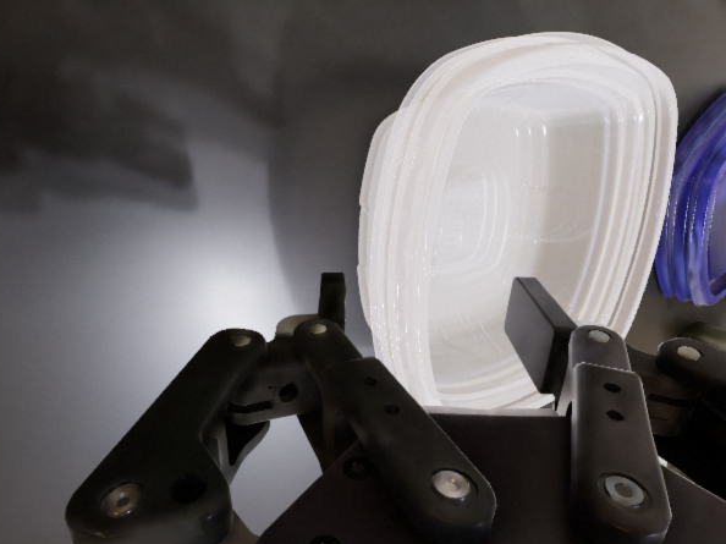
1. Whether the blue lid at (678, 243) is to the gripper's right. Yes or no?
yes
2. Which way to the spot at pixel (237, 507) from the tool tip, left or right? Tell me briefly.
left
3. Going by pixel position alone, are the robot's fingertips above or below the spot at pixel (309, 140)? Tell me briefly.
In the photo, the robot's fingertips are below the spot at pixel (309, 140).
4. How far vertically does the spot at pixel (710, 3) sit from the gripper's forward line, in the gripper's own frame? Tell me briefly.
11.4 cm up relative to the gripper axis.
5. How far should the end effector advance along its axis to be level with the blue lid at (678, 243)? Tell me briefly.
Still 24.3 cm.
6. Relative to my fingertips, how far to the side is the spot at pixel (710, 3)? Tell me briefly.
Looks like 24.9 cm to the right.
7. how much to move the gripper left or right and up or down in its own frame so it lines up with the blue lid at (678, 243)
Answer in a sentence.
The sideways and vertical offset from the gripper's axis to the blue lid at (678, 243) is 26.3 cm to the right and 6.7 cm down.
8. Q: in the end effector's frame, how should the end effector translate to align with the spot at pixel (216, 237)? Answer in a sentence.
It needs 8.3 cm to the left and 0.5 cm up.
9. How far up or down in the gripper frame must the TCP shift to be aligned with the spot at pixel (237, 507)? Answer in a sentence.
Shift 14.7 cm down to line up.
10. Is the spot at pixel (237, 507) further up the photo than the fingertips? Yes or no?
No.
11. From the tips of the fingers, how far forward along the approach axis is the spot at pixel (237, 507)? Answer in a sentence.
I'd say 3.4 cm.
